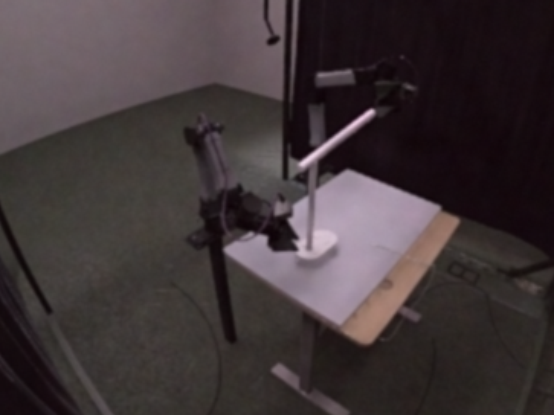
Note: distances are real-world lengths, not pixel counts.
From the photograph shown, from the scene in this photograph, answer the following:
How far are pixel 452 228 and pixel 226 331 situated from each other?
1.117m

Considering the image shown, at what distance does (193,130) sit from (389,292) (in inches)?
31.17

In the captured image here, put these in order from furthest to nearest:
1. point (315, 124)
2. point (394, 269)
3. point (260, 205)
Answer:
point (315, 124), point (394, 269), point (260, 205)

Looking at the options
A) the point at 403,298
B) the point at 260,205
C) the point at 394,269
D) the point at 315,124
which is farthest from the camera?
the point at 315,124

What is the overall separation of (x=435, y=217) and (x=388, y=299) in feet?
1.772

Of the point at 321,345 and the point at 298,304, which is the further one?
the point at 321,345

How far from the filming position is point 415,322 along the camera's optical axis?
1.719 meters

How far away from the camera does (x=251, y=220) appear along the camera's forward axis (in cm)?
100.9

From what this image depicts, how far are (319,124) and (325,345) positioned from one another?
928 mm

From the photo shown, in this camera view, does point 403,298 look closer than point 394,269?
Yes

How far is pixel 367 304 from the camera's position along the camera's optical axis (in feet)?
3.469

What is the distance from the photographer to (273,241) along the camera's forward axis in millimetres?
1072

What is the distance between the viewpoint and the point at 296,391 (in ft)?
4.738

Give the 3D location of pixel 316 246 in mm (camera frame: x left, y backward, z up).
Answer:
(-133, -1212, -132)

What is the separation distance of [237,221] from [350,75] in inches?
28.80

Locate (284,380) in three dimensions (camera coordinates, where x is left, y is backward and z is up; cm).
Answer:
(-2.1, -148.0, -76.7)

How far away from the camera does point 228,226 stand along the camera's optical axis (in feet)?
4.351

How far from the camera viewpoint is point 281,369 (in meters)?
1.526

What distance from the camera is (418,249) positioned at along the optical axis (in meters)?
1.260

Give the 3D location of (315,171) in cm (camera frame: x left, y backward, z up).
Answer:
(-10.9, -102.6, 10.2)

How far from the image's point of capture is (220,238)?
1340 millimetres

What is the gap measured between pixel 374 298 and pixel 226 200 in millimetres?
542

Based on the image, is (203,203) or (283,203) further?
(203,203)
